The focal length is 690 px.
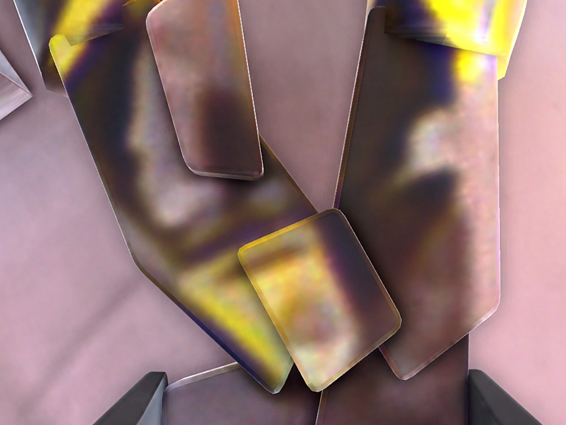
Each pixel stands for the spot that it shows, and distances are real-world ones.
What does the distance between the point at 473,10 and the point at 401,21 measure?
1.1 cm

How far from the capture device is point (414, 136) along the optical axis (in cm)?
11.1

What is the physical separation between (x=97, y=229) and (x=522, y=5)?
9.3cm

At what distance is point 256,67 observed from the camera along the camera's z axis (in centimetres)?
15.0

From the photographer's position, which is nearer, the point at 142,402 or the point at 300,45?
the point at 142,402

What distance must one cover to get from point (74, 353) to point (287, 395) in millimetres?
55

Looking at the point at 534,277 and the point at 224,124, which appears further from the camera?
the point at 534,277

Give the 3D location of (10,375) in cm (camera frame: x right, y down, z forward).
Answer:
(-5.6, 3.4, 14.3)

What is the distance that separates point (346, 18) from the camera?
0.494 feet

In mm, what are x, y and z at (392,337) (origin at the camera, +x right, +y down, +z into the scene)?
(17, 19, 106)

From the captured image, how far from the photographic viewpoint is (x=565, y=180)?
0.467ft

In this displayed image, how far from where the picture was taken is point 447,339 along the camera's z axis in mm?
106

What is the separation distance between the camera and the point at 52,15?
11.1 cm

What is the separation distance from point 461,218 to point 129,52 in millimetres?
59

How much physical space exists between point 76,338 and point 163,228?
51 mm

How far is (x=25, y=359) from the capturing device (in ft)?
0.47

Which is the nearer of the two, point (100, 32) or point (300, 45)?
point (100, 32)

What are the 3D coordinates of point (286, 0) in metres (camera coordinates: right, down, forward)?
(0.001, -0.047, 0.152)

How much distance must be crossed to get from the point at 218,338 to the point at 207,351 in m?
0.04

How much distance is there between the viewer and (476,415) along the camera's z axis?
3.99 inches

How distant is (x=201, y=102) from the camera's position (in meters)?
0.10
